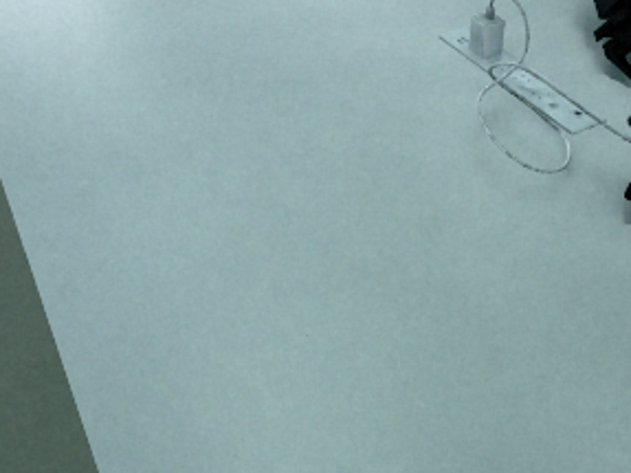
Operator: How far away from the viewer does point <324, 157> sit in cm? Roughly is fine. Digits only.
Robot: 86
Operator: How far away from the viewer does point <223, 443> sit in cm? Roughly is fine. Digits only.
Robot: 60
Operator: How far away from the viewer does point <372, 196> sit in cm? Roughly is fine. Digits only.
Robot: 80
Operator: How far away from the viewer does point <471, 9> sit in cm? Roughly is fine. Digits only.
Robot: 113
